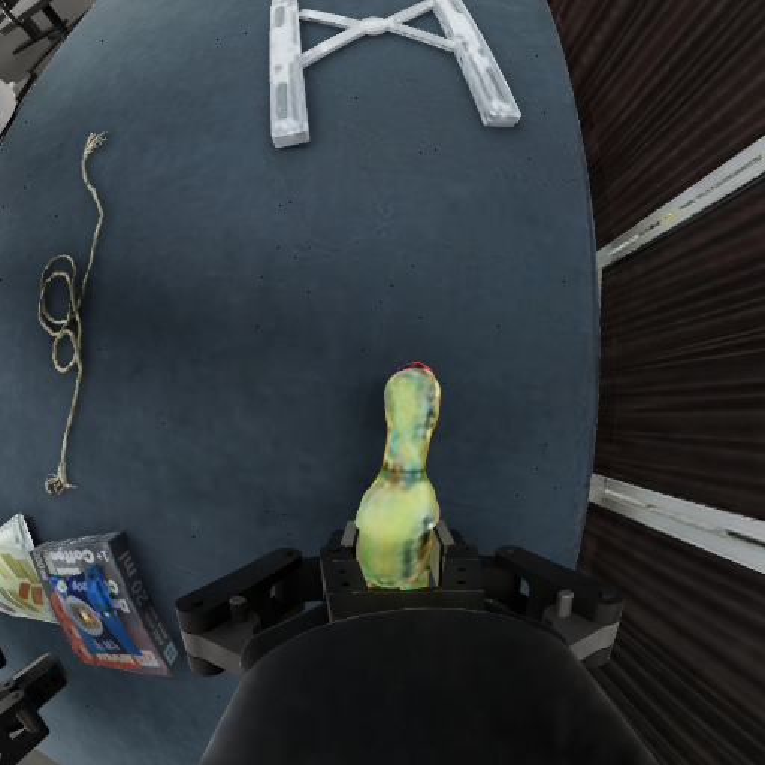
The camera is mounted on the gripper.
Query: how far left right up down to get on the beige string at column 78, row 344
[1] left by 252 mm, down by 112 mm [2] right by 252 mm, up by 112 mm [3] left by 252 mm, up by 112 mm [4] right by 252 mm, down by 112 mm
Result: [3]
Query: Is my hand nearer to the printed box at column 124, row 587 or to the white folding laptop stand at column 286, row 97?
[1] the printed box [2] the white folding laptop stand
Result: [1]
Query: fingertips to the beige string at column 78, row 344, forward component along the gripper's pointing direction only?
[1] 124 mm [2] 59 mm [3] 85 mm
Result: [2]
